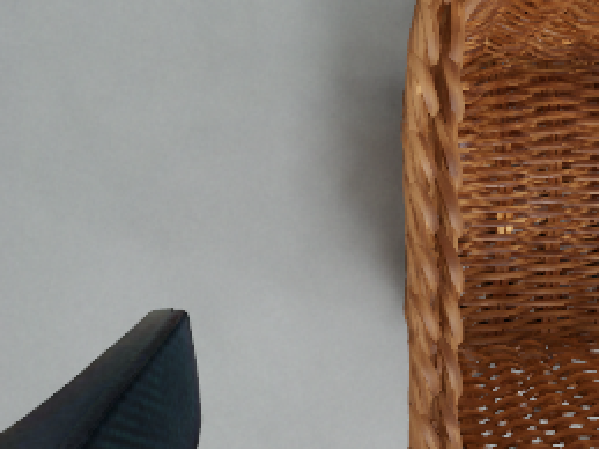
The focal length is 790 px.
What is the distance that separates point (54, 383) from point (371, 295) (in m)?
0.120

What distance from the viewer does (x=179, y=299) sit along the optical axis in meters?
0.292

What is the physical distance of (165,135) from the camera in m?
0.281

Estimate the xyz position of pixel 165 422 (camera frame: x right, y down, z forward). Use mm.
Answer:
(-18, 26, 107)

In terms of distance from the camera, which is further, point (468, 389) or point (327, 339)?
point (327, 339)

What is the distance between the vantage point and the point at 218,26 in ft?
0.912

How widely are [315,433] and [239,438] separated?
30mm

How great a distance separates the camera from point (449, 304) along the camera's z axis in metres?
0.212

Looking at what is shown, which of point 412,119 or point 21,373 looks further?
point 21,373

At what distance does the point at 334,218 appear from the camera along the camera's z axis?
30.0 centimetres

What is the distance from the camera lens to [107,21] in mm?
270

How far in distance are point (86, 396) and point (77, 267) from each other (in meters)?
0.195

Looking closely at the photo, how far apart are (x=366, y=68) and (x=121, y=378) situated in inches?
8.43

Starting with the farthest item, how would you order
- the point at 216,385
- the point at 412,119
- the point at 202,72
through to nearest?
the point at 216,385, the point at 202,72, the point at 412,119

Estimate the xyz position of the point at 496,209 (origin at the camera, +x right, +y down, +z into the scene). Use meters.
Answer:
(0.075, -0.006, 0.295)

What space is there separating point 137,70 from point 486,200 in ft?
0.445

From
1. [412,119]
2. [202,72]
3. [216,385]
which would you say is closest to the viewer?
[412,119]

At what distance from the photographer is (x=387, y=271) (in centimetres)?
30.9

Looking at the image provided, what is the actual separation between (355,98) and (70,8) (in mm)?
102

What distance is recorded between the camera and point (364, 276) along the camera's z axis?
12.09 inches

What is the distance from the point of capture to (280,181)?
0.961 feet

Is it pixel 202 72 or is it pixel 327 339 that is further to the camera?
pixel 327 339

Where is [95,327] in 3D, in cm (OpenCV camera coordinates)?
(-7.2, 3.6, 28.7)
